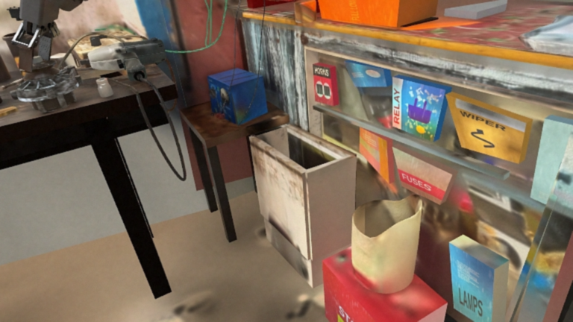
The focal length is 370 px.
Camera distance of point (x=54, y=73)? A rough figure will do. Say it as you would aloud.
eighty-two centimetres

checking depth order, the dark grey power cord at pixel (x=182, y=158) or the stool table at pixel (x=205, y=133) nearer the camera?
the dark grey power cord

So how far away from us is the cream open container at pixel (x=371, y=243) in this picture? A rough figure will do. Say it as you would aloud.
eighty-five centimetres

